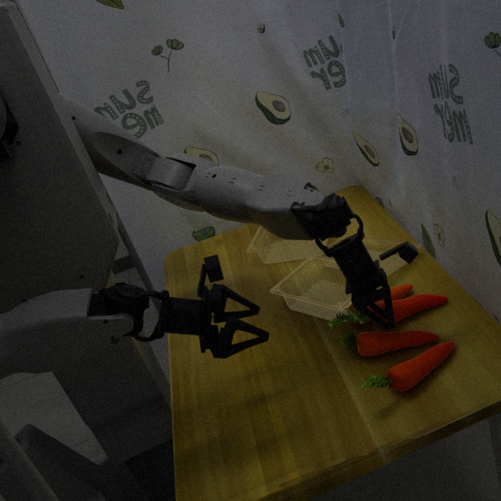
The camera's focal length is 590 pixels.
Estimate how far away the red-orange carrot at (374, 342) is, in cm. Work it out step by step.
Real size: about 14.9 cm
Opposite edges: (340, 342), (424, 343)
Size in pixels = sqrt((424 - 340)^2 + (343 - 342)^2) = 84 px
Distance from the camera = focal length * real size / size in pixels = 590 * 14.9 / 84 = 104.7 cm
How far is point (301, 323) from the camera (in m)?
1.205
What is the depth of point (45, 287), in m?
1.049
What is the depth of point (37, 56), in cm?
100.9
